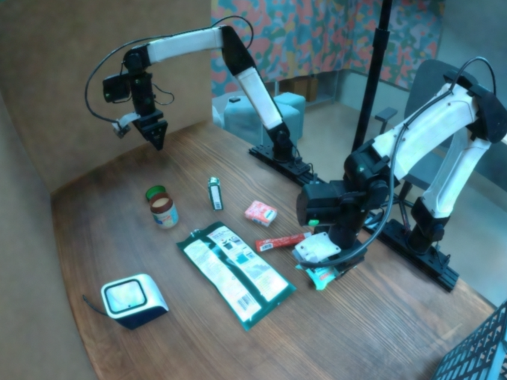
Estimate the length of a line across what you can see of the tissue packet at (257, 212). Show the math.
True size ≈ 7.4 cm
Endpoints: (248, 208), (273, 219)
Size in the image = √((273 - 248)² + (219 - 208)²) = 27 px
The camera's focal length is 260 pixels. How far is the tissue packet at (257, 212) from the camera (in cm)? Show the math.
Distance from the camera = focal length · true size / size in the image = 260 · 7.4 / 27 = 71.3 cm
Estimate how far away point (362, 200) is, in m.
0.378
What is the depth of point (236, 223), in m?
0.671
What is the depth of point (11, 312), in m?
0.210
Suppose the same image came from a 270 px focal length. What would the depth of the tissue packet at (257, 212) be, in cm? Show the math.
Distance from the camera = focal length · true size / size in the image = 270 · 7.4 / 27 = 74.0 cm
